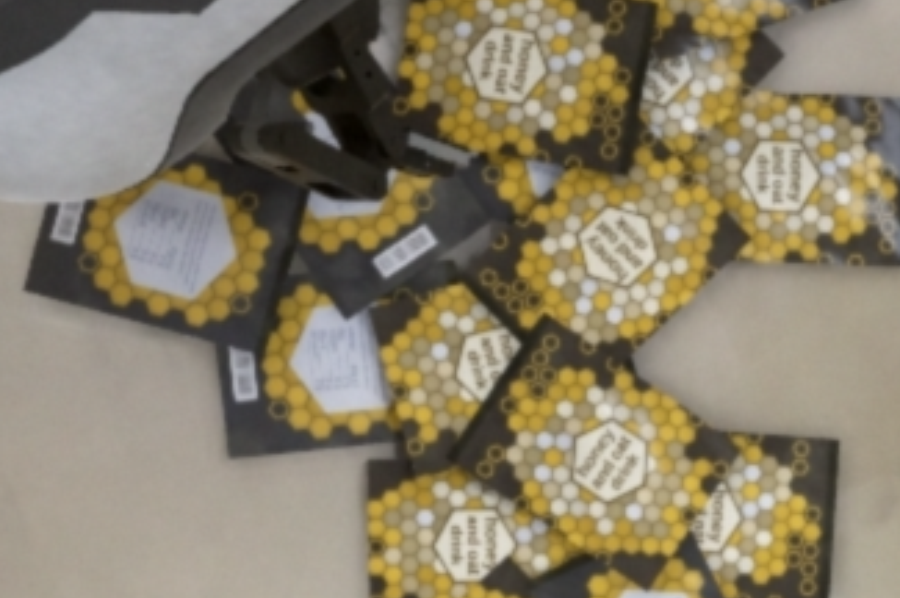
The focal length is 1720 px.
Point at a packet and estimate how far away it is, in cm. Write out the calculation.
Pixel: (527, 98)
Edges: (402, 48), (642, 89)
Size in the image = √((642 - 402)² + (89 - 48)²) = 243 px
Real size ≈ 10.4 cm
Depth = focal length × real size / size in the image = 1720 × 10.4 / 243 = 73.6 cm
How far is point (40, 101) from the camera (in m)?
0.390
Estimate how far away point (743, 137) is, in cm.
75.3
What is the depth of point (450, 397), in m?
0.734
